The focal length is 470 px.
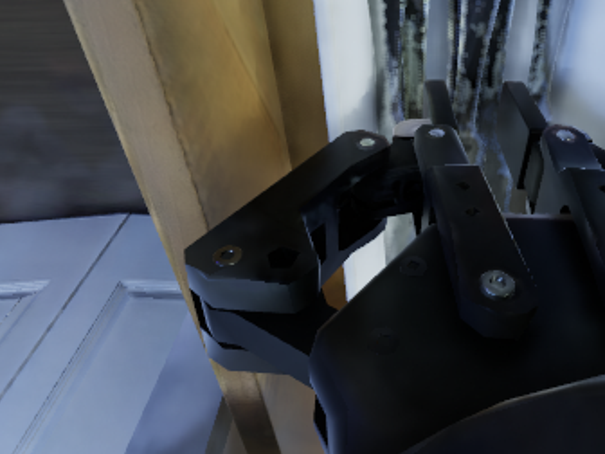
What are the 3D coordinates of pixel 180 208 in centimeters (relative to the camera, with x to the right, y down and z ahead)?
(-2.8, -0.7, 13.2)

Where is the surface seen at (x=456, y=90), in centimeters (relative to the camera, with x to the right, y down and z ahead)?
(6.1, -5.4, 16.6)

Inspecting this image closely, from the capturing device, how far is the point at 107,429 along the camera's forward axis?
910mm

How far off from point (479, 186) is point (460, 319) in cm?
3.0

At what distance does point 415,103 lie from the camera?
0.18 meters

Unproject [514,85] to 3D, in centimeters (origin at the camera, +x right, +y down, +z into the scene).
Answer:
(7.3, -4.9, 14.2)

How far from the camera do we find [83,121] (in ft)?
3.82

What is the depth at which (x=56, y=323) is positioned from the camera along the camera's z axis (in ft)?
3.52

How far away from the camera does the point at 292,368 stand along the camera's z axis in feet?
0.29

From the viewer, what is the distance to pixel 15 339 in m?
1.06

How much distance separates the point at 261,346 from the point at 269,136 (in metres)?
0.11

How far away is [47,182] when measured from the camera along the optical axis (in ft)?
4.31

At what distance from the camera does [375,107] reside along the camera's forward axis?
0.610 feet

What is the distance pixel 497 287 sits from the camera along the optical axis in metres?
0.07
